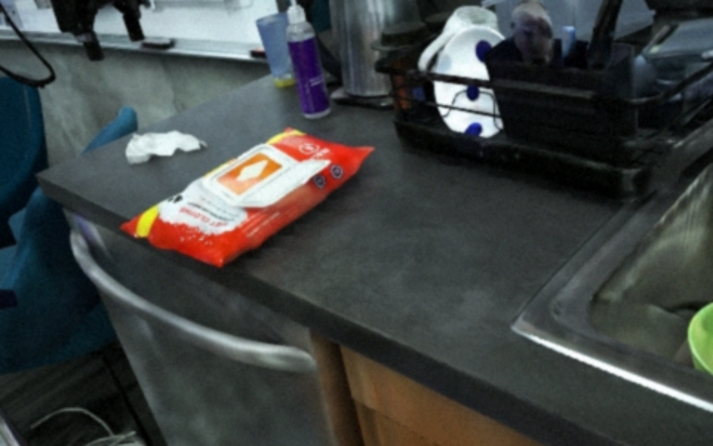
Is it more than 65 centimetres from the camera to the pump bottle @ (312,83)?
Yes
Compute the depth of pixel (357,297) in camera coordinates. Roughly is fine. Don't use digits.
Sixty centimetres
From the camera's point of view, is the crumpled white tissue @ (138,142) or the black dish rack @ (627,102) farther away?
The crumpled white tissue
